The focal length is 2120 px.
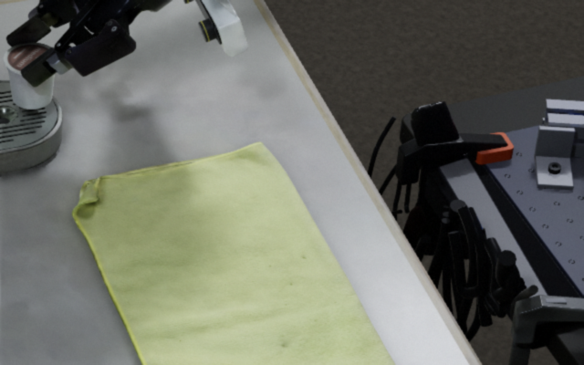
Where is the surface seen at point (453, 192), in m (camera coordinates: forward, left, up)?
(1.961, -0.150, -0.010)

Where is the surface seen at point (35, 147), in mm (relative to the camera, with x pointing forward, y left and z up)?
(1919, 233, 32)

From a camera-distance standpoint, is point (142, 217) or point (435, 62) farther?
point (435, 62)

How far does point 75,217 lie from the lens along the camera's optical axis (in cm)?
187.8

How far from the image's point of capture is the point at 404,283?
1.848 meters

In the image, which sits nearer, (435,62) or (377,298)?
(377,298)

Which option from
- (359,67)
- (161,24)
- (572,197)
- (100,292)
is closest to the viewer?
(100,292)

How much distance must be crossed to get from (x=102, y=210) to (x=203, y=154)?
0.127m

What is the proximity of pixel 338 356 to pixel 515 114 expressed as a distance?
0.426 m

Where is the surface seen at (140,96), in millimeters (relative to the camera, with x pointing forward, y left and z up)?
(2032, 146, 83)

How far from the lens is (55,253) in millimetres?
1852

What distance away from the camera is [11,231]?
1.871 m

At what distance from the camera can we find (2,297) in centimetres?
180.4

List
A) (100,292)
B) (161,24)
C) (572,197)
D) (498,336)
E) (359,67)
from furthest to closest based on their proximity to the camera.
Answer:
(359,67), (498,336), (161,24), (572,197), (100,292)

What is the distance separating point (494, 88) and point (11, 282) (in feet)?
5.373

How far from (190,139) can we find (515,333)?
372 millimetres

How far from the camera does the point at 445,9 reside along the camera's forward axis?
11.491 feet

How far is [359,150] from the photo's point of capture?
10.504 feet

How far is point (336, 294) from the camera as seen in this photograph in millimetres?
1817

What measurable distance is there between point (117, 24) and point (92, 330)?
0.899 ft

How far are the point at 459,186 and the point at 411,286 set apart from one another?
15.8 centimetres

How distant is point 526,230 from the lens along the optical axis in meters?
1.932

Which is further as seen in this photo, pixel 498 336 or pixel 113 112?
pixel 498 336
